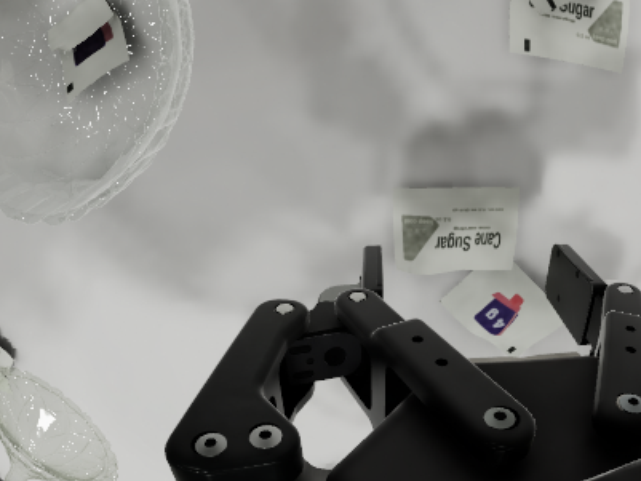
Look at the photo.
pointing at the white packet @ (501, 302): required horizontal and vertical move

2.4 cm right; 3.1 cm down

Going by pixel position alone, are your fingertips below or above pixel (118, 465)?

above

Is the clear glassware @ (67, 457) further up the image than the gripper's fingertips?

no

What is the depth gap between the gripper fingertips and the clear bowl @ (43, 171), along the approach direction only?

0.6 cm

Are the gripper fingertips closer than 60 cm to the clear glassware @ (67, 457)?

yes

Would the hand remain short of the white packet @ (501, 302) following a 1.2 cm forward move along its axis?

yes

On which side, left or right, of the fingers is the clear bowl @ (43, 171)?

left

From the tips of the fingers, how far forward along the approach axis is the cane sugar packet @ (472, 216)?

2.7 cm

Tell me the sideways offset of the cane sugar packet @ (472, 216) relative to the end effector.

0.7 cm right

